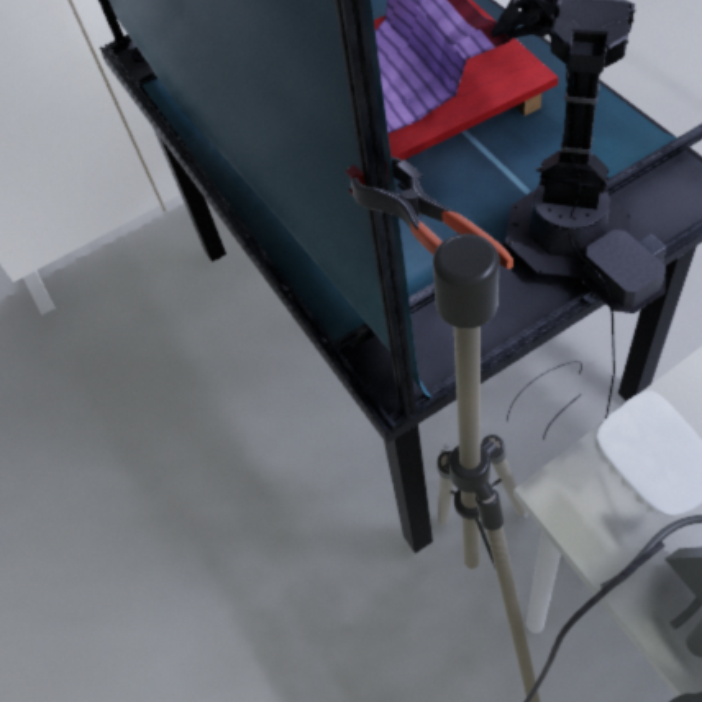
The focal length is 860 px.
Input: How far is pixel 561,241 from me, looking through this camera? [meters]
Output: Approximately 1.42 m.
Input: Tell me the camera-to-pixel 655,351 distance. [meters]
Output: Approximately 1.92 m.
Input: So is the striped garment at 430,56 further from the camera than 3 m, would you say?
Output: No.
